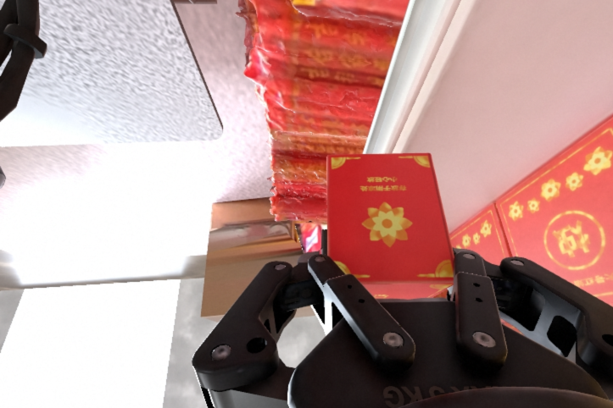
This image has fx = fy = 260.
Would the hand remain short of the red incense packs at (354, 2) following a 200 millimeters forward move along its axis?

yes

